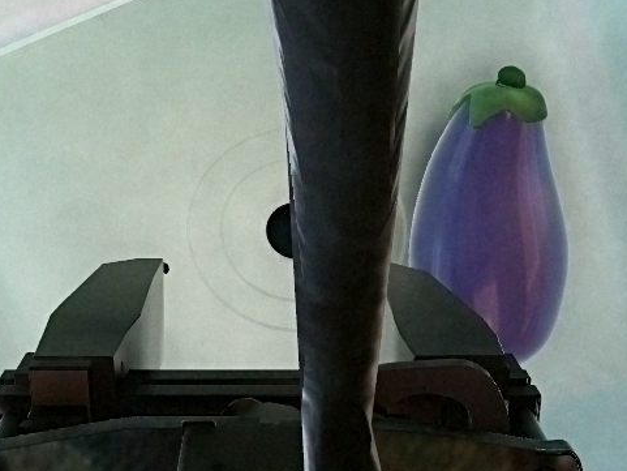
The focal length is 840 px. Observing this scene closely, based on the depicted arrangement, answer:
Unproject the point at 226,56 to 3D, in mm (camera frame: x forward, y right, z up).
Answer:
(230, -24, 50)

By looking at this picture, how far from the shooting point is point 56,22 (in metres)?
0.172

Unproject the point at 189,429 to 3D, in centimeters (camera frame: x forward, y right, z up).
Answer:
(13.2, -1.9, -3.0)

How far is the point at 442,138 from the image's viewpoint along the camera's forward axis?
0.712ft

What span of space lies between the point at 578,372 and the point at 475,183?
92mm

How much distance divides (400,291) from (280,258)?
0.080 m

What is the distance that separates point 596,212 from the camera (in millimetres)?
251

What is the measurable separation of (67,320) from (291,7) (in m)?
0.140

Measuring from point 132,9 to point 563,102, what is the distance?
0.123 metres

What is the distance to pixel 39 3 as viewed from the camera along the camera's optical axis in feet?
0.548

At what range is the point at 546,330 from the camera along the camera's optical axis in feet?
0.726

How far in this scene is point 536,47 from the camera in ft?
0.769

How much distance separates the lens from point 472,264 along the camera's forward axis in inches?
8.32

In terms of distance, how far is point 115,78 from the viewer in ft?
0.755

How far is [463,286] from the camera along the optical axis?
0.700 feet

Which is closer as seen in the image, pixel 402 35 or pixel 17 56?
pixel 402 35

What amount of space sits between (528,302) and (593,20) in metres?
0.077

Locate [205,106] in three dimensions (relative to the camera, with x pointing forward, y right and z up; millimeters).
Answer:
(234, -31, 36)

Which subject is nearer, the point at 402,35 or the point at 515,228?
the point at 402,35
